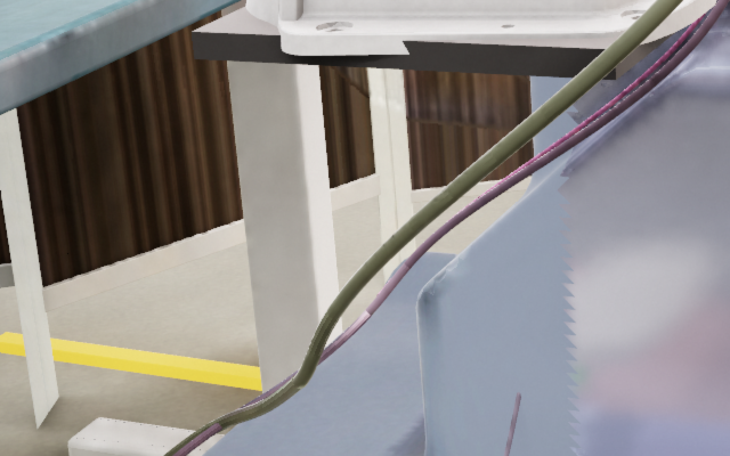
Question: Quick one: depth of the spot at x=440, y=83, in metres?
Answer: That's 2.4 metres.

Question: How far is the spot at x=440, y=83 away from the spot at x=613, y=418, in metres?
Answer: Close to 1.4 metres.

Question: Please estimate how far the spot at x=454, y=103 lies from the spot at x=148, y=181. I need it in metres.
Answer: About 0.4 metres, straight-line.

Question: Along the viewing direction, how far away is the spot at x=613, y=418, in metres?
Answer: I'd say 1.1 metres.

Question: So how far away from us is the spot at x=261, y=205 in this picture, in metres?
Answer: Maybe 1.9 metres.

